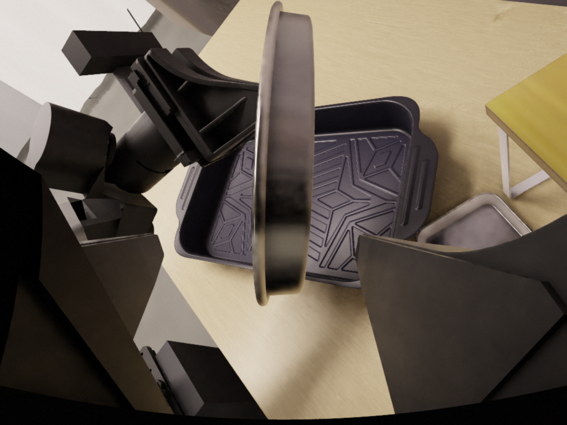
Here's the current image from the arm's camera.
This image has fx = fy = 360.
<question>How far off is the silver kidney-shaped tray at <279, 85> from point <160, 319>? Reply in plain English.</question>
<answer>The real-world distance between point <160, 319> and the silver kidney-shaped tray at <279, 85> is approximately 69.9 inches.</answer>
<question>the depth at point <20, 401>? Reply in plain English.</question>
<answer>The estimated depth of point <20, 401> from the camera is 0.6 inches.</answer>
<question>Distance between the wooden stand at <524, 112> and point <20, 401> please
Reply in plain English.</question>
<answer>A straight line from the wooden stand at <524, 112> to point <20, 401> would be 14.6 inches long.</answer>
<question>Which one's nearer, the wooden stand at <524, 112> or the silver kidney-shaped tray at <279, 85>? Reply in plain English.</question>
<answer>Comparing the wooden stand at <524, 112> and the silver kidney-shaped tray at <279, 85>, the smaller distance from the camera belongs to the silver kidney-shaped tray.</answer>
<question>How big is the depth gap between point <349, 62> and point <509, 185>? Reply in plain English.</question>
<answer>Relative to the camera, point <349, 62> is deeper than point <509, 185> by 10.5 inches.</answer>
